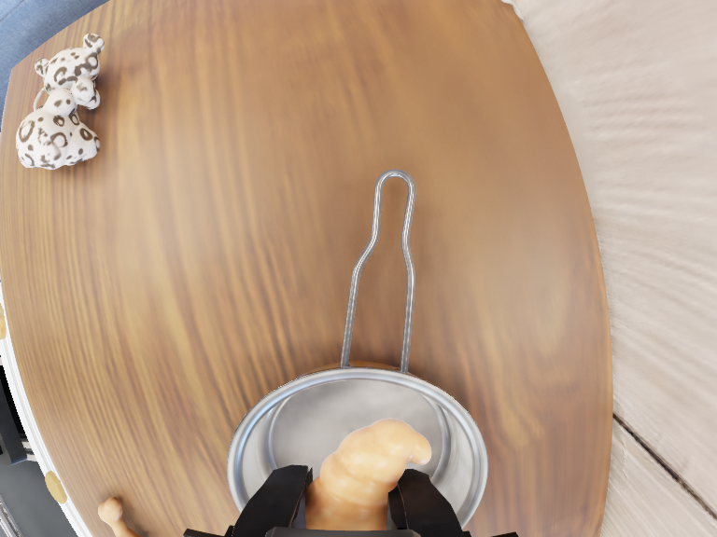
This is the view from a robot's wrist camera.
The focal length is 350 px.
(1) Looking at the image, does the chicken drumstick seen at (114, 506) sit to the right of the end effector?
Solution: no
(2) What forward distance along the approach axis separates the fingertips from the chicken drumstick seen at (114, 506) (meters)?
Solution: approximately 0.016 meters
